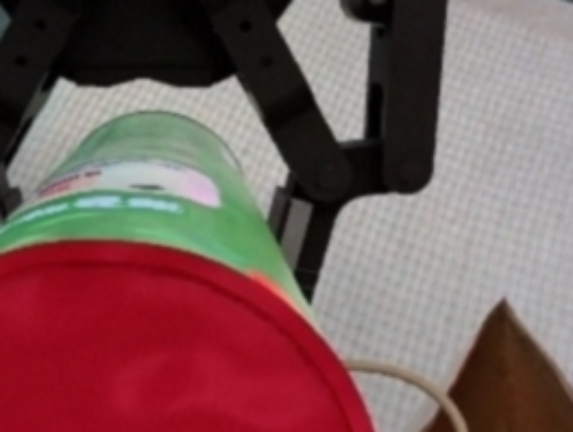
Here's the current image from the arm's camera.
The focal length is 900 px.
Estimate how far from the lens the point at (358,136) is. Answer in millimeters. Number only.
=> 725
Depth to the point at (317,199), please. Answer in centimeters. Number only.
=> 21.5
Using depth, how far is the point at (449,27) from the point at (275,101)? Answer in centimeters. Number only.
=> 62.9
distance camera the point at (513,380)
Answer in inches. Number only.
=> 13.3
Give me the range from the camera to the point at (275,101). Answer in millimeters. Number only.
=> 205
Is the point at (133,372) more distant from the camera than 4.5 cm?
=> Yes
